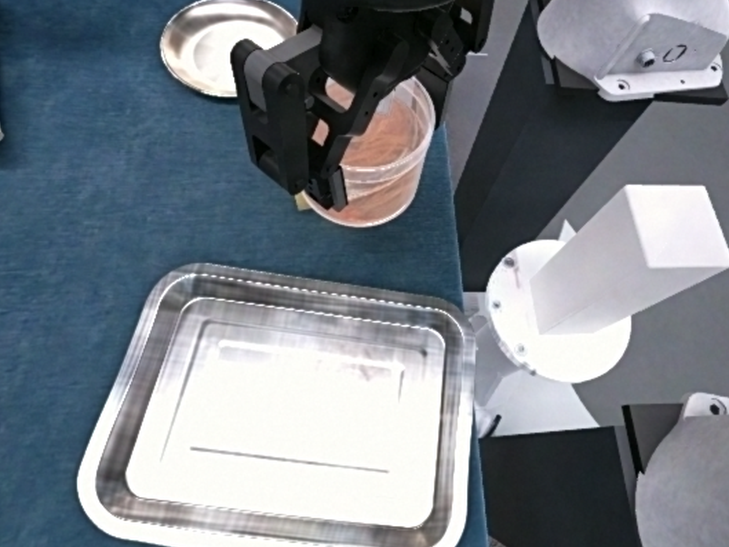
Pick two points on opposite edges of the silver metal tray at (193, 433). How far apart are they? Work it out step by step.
True size ≈ 25.0 cm
Edges: (110, 393), (469, 447)
Size in pixels = √((469 - 110)² + (447 - 393)²) = 363 px
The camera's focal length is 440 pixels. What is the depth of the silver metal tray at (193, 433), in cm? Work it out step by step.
Distance from the camera = focal length · true size / size in pixels = 440 · 25.0 / 363 = 30.3 cm
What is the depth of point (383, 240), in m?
0.39
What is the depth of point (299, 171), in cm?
18.4
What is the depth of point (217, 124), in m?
0.41
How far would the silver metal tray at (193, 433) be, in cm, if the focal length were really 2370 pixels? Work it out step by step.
Distance from the camera = focal length · true size / size in pixels = 2370 · 25.0 / 363 = 163.2 cm
